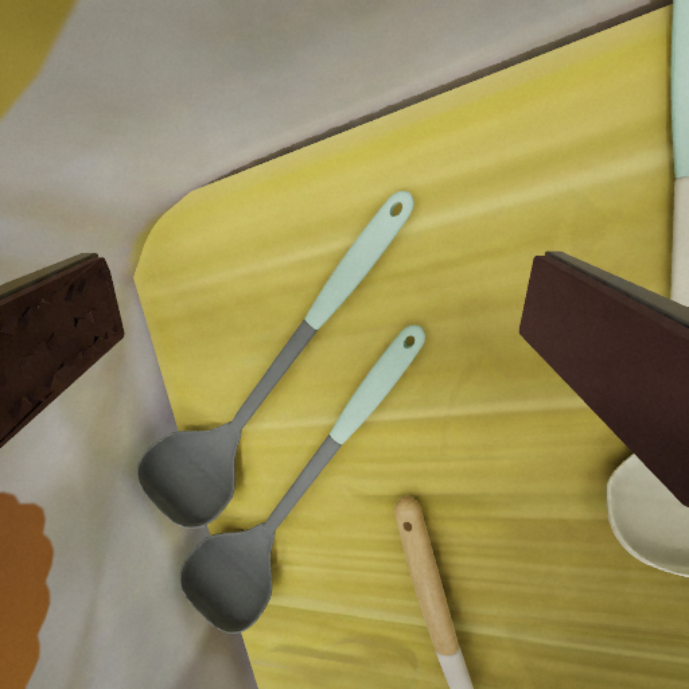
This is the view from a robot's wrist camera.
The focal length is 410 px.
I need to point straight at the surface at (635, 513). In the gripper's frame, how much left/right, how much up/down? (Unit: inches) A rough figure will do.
Right by 7 inches, down by 6 inches.
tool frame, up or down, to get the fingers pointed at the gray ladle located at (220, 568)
Down.
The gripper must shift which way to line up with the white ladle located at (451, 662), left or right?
Right.
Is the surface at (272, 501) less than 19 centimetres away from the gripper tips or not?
No.
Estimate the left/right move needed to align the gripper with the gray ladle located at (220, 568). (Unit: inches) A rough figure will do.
Left by 4 inches.
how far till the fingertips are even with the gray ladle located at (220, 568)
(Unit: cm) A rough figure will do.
17 centimetres.
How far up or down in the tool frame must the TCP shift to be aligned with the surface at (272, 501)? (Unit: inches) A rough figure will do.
Down by 10 inches.
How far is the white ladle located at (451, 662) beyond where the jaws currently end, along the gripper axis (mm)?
80 millimetres.
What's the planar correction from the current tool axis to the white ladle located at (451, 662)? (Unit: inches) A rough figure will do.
Right by 3 inches, down by 13 inches.
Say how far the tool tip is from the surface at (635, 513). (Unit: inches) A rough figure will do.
10 inches.
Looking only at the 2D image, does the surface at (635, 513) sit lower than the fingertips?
Yes.
